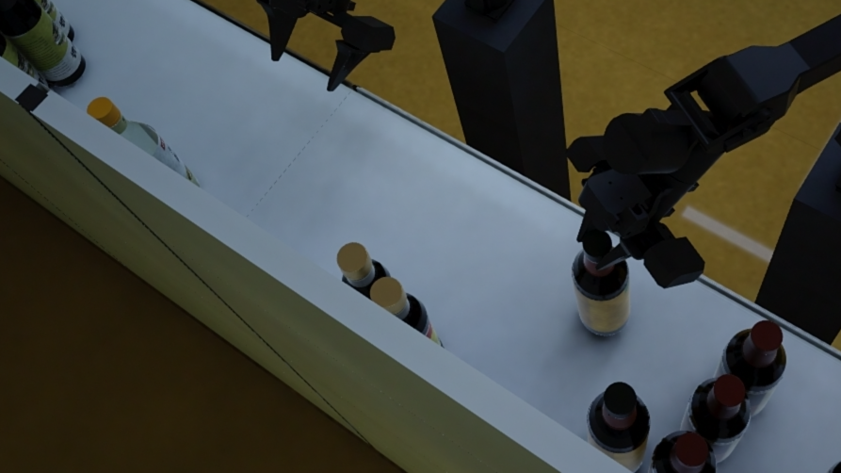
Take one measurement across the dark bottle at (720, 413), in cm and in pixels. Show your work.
Physical size ≈ 6.7 cm
Endpoints: (694, 390), (743, 434)
Size in pixels = √((743 - 694)² + (434 - 390)²) = 66 px
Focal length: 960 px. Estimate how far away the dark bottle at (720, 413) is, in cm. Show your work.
Depth = focal length · physical size / size in pixels = 960 · 6.7 / 66 = 97.5 cm
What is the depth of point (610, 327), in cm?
120.6
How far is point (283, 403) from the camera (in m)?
2.47
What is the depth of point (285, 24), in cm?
118.6
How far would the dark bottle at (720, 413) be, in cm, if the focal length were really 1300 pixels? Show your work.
Depth = focal length · physical size / size in pixels = 1300 · 6.7 / 66 = 132.0 cm
